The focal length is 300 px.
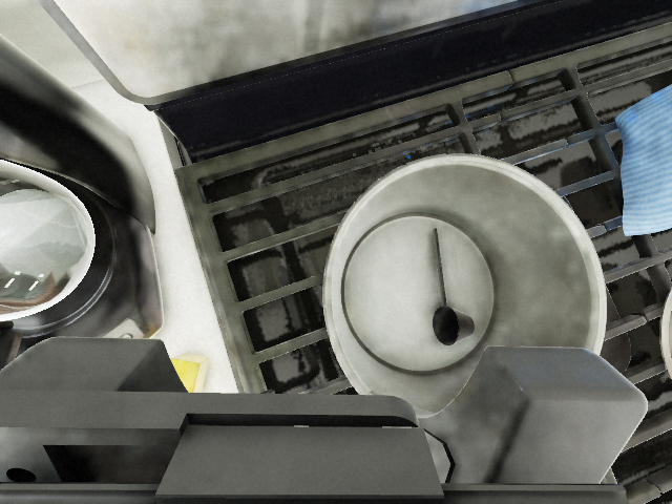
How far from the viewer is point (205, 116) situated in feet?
0.953

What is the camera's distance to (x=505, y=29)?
0.322 m

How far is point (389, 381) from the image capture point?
0.244 meters

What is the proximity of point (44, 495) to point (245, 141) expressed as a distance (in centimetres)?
34.8

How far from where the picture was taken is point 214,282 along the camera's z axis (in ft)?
0.940

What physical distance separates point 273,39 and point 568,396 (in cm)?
24.9

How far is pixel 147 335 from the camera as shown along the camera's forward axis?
0.290m

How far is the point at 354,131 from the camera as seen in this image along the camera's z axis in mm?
313

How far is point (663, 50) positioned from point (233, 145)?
0.575 metres

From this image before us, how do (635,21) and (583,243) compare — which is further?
(635,21)

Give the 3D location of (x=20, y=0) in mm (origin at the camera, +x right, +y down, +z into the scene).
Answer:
(-272, -216, 260)

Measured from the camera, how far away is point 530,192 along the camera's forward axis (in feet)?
0.723

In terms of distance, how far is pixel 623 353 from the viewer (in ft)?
1.120

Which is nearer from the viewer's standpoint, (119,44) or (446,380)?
(119,44)

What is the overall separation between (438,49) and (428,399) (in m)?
0.338

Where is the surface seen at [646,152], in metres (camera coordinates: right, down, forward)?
(0.314, -0.100, 0.305)

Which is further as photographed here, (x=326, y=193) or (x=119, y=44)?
(x=326, y=193)

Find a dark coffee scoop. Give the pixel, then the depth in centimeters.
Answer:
(446, 321), 29.0 centimeters
